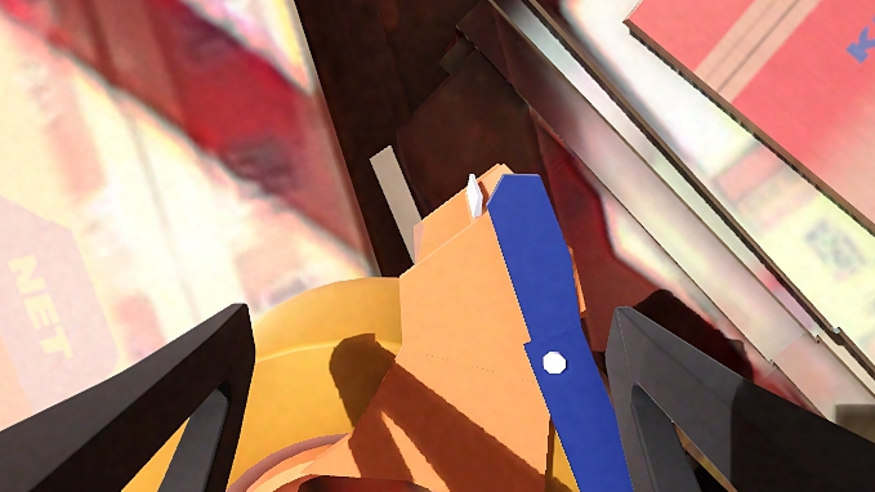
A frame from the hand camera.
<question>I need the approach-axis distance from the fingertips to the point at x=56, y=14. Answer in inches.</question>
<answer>roughly 4.0 in</answer>
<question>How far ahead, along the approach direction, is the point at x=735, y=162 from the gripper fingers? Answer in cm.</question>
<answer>roughly 14.7 cm</answer>
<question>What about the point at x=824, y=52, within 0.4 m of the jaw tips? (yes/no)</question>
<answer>yes</answer>
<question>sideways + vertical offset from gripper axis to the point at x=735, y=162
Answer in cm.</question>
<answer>right by 13.6 cm; down by 3.2 cm</answer>
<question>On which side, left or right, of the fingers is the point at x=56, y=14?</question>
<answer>left</answer>
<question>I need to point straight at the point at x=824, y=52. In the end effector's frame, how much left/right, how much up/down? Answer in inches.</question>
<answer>right by 6.3 in; up by 0.7 in</answer>
